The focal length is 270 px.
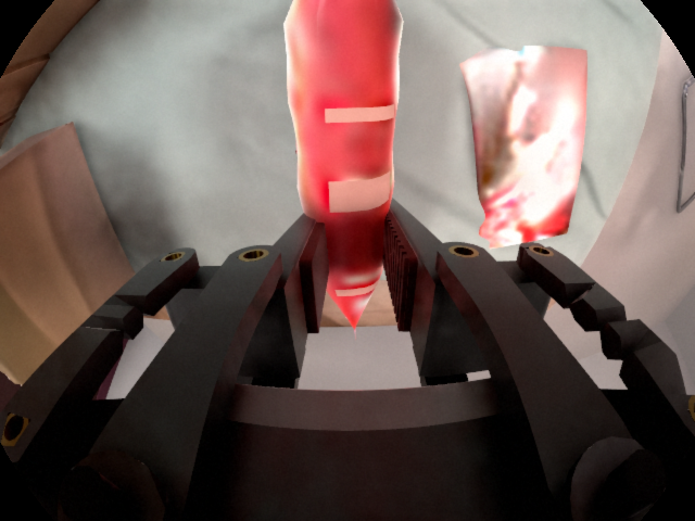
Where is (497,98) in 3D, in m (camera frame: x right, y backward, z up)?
(0.101, -0.139, 0.109)

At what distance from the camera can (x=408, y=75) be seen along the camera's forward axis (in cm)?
14.0

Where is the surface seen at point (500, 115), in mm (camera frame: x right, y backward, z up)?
(106, -147, 100)

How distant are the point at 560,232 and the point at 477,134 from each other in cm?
15.4

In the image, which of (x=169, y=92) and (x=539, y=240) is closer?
(x=169, y=92)

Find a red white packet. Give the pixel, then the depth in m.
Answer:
(531, 136), 0.153 m

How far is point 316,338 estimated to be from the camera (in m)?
1.36

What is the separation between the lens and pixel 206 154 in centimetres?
17.6

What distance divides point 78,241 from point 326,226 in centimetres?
26.3

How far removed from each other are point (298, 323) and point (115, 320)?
0.123 feet

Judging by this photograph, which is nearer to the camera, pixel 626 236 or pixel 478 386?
pixel 478 386

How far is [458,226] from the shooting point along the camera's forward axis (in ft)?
0.73

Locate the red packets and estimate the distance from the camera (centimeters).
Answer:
(330, 97), 6.0 centimeters

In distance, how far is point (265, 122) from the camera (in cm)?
16.2

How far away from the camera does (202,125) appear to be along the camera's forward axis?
15.9 cm

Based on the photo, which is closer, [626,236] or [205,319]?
[205,319]

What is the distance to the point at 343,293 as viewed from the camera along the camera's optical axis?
112 millimetres

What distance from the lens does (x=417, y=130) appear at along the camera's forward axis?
6.57 inches

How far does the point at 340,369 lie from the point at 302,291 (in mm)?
1732
